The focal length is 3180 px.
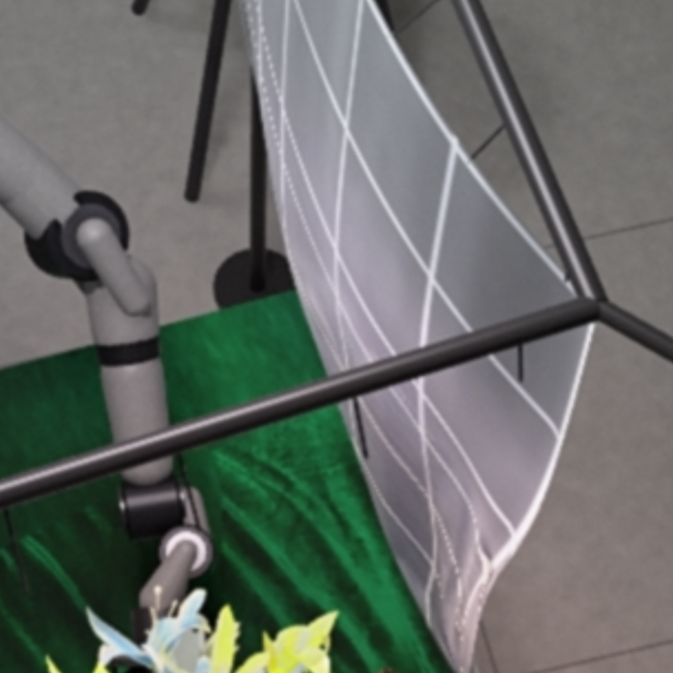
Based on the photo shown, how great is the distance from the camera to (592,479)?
4.205 meters

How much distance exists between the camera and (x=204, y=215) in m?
4.379

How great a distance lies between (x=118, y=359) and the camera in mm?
3111

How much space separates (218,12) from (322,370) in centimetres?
81.9

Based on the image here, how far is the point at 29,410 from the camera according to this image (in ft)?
11.164

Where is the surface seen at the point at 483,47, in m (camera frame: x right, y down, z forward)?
(0.108, -0.212, 2.345)

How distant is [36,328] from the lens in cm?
428.9

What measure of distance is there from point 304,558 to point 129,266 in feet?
1.398

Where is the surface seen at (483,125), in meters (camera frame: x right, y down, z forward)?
(0.205, -0.295, 4.461)

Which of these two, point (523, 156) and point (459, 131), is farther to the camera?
point (459, 131)

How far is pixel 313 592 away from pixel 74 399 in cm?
34.0

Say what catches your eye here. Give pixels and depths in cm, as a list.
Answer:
- blue lily (160,632): 303.8 cm

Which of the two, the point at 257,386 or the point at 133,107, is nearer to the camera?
the point at 257,386

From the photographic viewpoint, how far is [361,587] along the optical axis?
331.6cm

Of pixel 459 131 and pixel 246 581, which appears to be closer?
pixel 246 581

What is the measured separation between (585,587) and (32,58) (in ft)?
3.614

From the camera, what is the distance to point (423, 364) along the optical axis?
222.1 centimetres

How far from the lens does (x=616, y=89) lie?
4.494 meters
